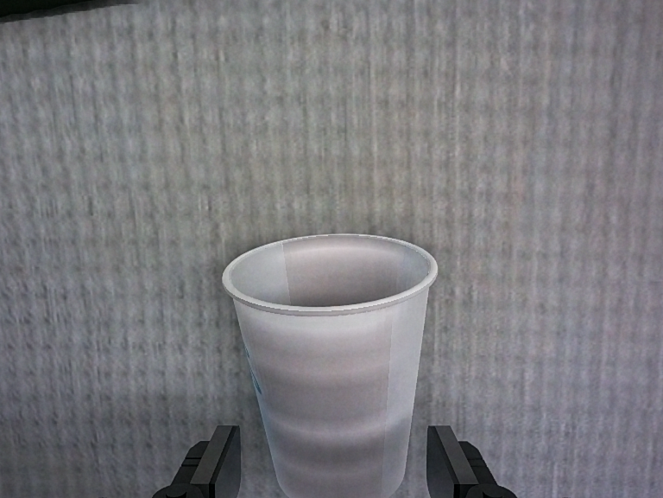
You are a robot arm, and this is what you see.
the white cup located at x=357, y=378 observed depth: 0.169 m
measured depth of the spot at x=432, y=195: 0.222 m
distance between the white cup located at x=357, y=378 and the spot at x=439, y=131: 0.104 m
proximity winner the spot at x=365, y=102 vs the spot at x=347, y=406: the spot at x=347, y=406
